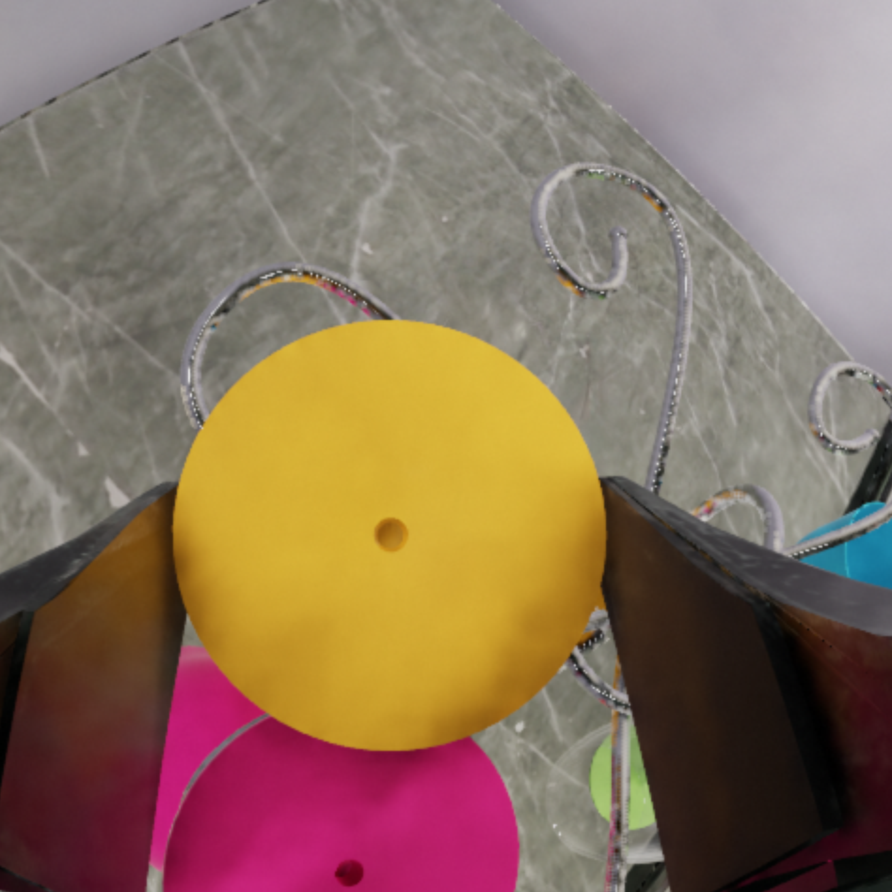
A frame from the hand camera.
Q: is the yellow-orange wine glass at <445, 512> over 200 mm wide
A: nope
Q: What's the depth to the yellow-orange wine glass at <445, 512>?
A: 142 mm
